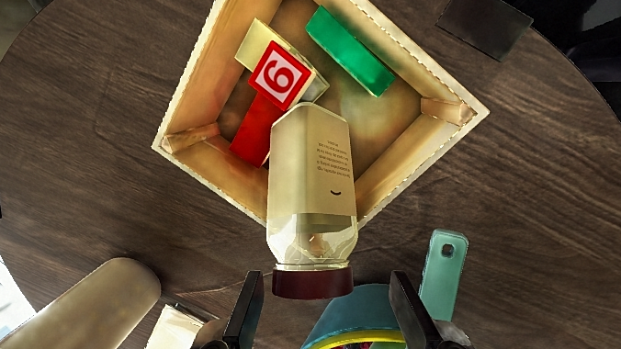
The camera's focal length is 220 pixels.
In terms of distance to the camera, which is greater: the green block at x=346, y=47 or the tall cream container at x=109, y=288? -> I think the tall cream container.
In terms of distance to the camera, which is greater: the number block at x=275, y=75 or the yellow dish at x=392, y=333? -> I think the yellow dish.
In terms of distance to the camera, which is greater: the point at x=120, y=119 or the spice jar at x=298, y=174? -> I think the point at x=120, y=119.
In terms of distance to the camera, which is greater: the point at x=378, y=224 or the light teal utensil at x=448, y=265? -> I think the point at x=378, y=224.
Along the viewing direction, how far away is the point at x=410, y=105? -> It's roughly 0.153 metres from the lens.
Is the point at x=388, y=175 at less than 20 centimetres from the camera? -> Yes
